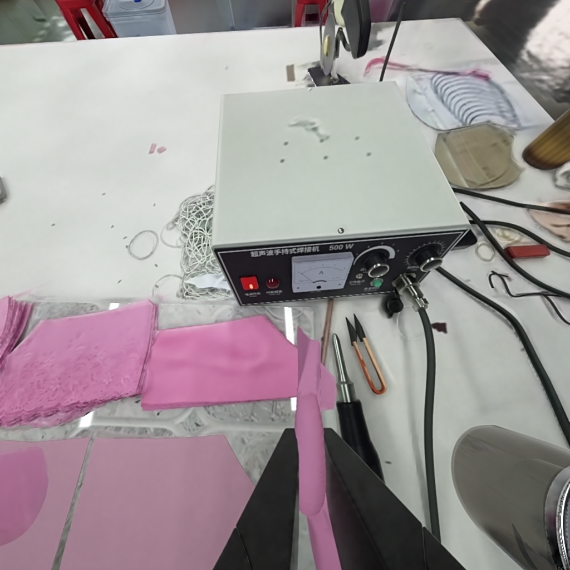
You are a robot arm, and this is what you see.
(1) i need the depth for the ultrasonic machine seen at (x=314, y=186)
Solution: The ultrasonic machine seen at (x=314, y=186) sits about 207 mm away.
(2) Which has the larger distance to the camera, the spot at pixel (x=259, y=108) or the striped whitish sheet seen at (x=456, y=97)?
Solution: I'd go with the striped whitish sheet seen at (x=456, y=97).
(3) I want to know how far the spot at pixel (x=411, y=178) is from the camera.
Solution: It's roughly 207 mm from the lens.
(4) Of the spot at pixel (x=294, y=220) and the spot at pixel (x=275, y=354), which lies nearer to the camera?
Solution: The spot at pixel (x=294, y=220) is closer.
(5) Which one is more distant from the lens: the spot at pixel (x=567, y=148) or the spot at pixel (x=462, y=241)?
Solution: The spot at pixel (x=567, y=148) is more distant.
